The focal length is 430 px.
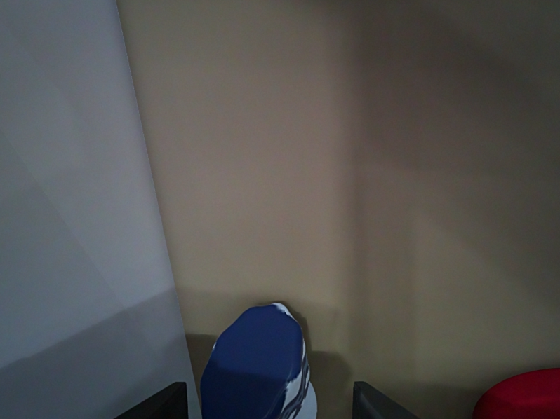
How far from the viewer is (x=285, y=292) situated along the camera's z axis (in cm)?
10.4

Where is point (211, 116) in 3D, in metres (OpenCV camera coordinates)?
(-0.014, -0.018, 0.085)

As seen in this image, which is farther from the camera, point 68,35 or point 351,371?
point 351,371

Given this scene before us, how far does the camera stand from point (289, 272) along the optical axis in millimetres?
100

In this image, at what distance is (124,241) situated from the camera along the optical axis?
94 millimetres

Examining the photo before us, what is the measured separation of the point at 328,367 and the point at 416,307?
3.3 centimetres

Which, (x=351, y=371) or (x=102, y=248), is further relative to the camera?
(x=351, y=371)

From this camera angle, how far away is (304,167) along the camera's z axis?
84mm

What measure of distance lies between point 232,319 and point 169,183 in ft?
0.14

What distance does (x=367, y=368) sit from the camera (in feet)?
0.36

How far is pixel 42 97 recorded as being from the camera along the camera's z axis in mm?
69

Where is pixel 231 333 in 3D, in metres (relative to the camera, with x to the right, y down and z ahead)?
(-0.011, 0.030, 0.102)

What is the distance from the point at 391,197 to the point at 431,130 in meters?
0.01

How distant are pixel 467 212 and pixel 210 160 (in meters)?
0.05

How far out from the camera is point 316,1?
0.07m

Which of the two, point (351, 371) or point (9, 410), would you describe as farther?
point (351, 371)

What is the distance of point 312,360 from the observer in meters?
0.11
